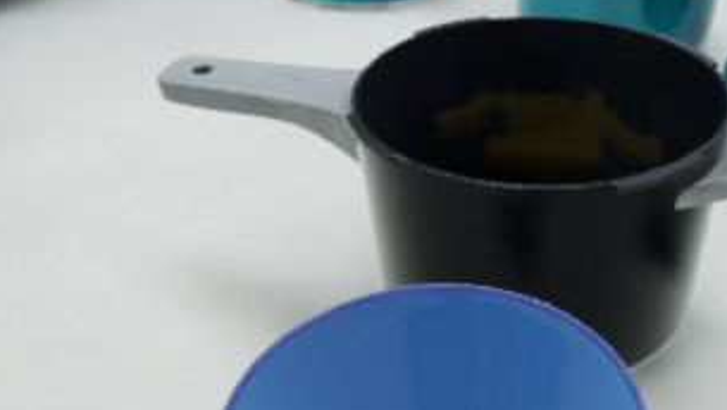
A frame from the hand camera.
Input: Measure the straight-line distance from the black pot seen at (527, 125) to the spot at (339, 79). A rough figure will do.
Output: About 8 cm.
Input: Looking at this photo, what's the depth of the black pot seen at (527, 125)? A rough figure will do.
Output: About 33 cm.
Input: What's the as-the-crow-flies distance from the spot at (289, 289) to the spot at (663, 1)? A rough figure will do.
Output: About 24 cm.
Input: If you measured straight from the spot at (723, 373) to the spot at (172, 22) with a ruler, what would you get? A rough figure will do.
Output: About 39 cm.
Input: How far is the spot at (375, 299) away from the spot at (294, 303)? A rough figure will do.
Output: About 13 cm.
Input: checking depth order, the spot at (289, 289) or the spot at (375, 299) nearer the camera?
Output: The spot at (375, 299).
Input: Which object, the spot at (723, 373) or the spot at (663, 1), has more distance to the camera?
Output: The spot at (663, 1).
